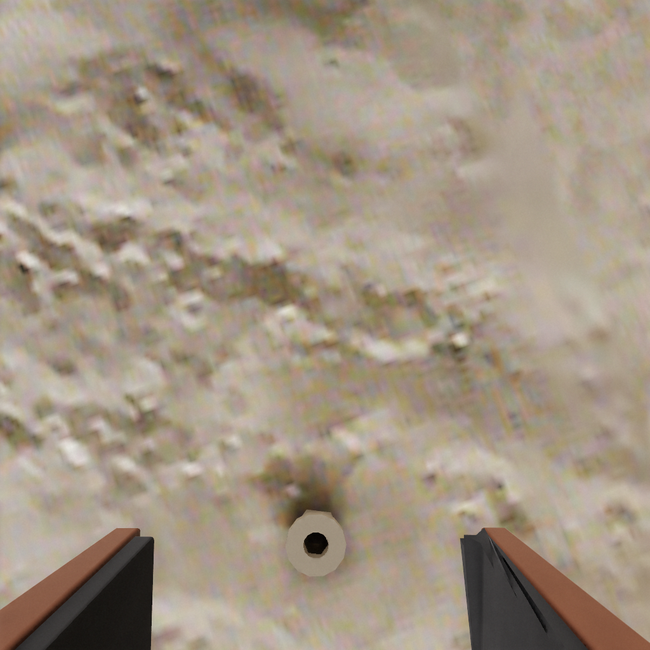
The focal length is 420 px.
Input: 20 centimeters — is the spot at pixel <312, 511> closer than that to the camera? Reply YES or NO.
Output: YES
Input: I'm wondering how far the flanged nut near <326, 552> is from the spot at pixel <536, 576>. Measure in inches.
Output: Straight line: 2.2 inches.
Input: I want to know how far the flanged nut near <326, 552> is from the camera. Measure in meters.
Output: 0.098 meters.
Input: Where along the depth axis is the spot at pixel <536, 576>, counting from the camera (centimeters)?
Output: That's 5.6 centimeters.
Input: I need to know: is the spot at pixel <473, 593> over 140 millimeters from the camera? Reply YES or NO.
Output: NO
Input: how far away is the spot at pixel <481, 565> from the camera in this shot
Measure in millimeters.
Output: Roughly 66 millimeters.
